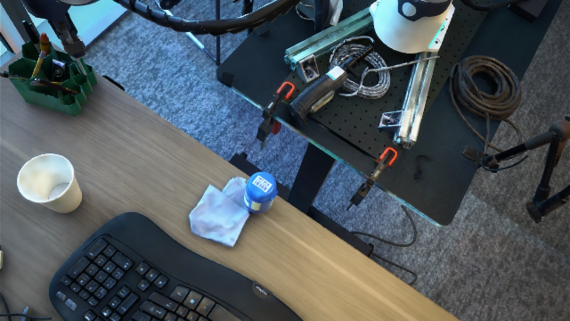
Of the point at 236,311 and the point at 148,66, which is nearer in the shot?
the point at 236,311

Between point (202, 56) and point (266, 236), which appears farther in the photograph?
point (202, 56)

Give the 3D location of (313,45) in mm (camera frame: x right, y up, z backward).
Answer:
(64, 260, -1009)

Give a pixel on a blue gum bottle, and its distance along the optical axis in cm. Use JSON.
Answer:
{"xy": [260, 198], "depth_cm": 79.5}

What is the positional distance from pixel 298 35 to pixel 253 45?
117 mm

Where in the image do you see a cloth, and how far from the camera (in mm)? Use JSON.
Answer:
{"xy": [220, 209], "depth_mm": 867}

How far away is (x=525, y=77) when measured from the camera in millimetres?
2099

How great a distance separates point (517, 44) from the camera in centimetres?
115.4

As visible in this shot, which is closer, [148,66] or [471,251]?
[471,251]

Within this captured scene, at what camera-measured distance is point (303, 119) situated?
92.6 centimetres

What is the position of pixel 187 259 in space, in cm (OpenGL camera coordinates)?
(-17.7, -18.1, -80.7)

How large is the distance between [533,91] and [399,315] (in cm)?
167.0

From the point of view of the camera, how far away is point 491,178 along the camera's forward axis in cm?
184.9

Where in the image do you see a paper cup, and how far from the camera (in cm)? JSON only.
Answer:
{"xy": [39, 185], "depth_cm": 80.0}

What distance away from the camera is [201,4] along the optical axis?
6.599 ft

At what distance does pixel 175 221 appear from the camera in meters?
0.854

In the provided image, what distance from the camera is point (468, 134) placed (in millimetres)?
1018

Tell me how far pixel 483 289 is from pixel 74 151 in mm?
1477

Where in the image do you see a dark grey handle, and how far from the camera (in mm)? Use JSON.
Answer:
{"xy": [297, 109], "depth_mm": 925}

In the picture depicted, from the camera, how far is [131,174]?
879 millimetres

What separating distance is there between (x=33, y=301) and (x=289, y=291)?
0.448 metres
